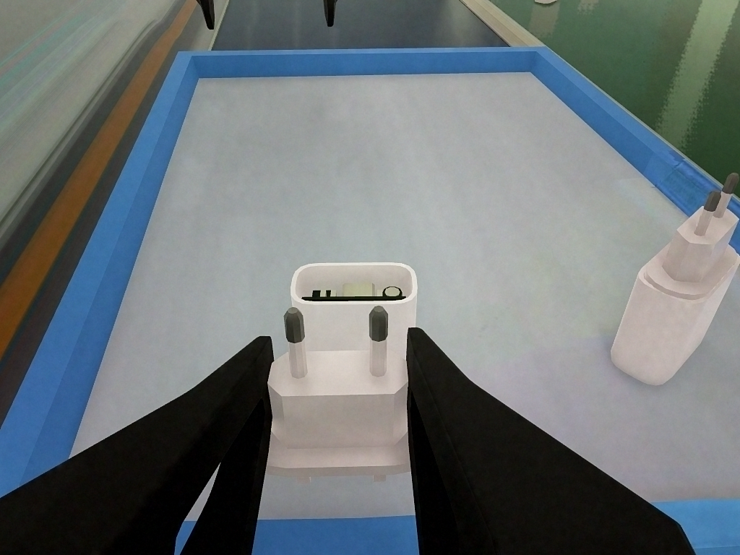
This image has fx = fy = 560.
the point at [281, 509] compared to the point at [79, 391], nearer	The point at [281, 509].
which nearer the white charger at pixel [650, 348] vs the point at [437, 147]	The white charger at pixel [650, 348].
the point at [281, 509] → the white charger at pixel [650, 348] length	156 mm.
the point at [437, 147] distance from the point at [87, 392]	290 mm.
